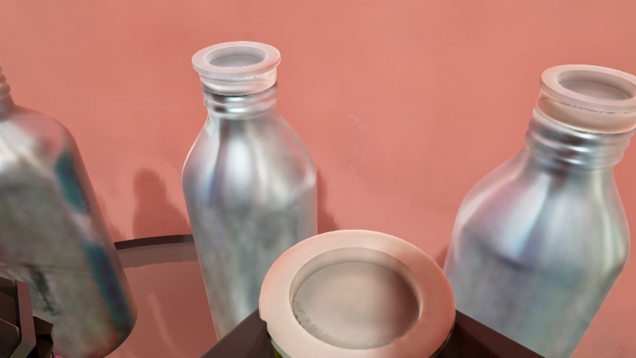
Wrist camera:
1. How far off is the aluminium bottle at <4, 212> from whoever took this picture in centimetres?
22.8
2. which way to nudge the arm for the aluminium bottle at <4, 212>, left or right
left
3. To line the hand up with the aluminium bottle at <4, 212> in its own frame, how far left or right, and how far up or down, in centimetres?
left by 16.6 and down by 3.0
